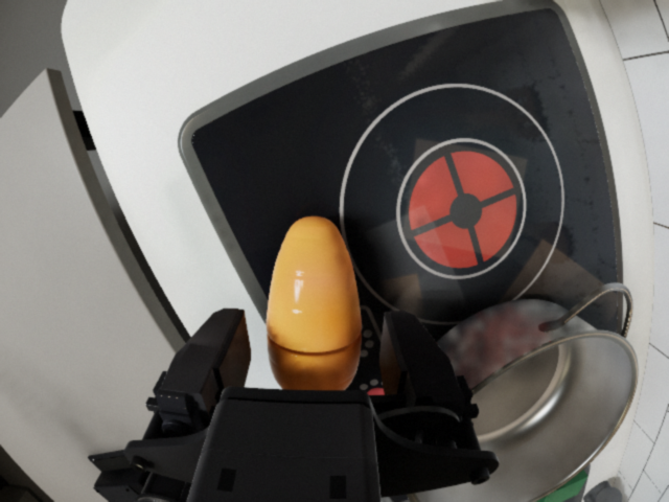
Q: how far is it the carrot near (317, 289) to the spot at pixel (89, 477)
[cm] Reply in plain English.
A: As the crow flies, the carrot near (317, 289) to the spot at pixel (89, 477) is 60.8 cm.
Q: Distance, the spot at pixel (460, 80) to the spot at pixel (604, 253) in cm? Reply in plain English.
A: Measured point to point, the spot at pixel (460, 80) and the spot at pixel (604, 253) are 12.0 cm apart.
Q: Depth order question: does the spot at pixel (558, 491) come after the carrot near (317, 289) going away from the camera? Reply YES or NO.
A: YES
Q: How far off is the spot at pixel (89, 477) from whoever took this picture in cm? Reply in plain English.
A: Measured from the camera, the spot at pixel (89, 477) is 37.2 cm away.
Q: I need to know if the spot at pixel (414, 76) is closer than 8.9 cm to the camera. Reply YES or NO.
A: NO
Q: Where along the depth axis is the spot at pixel (313, 122), counting from the camera in cm? Reply in plain English.
A: The distance from the camera to the spot at pixel (313, 122) is 12.4 cm.
Q: How much distance separates the camera from the spot at pixel (606, 487) in cm? Reply in plain English.
A: The distance between the camera and the spot at pixel (606, 487) comes out to 21.1 cm.
